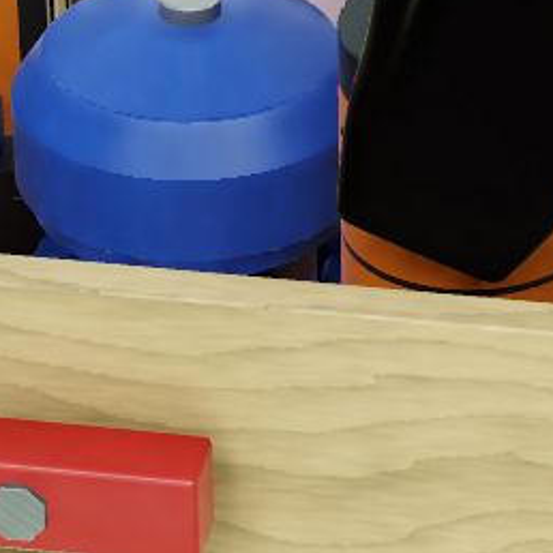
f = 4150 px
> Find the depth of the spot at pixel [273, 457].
45.3 cm
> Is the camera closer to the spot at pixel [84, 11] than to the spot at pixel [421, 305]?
no
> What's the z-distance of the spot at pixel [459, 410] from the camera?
44.5 cm
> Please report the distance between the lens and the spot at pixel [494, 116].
44.7 cm
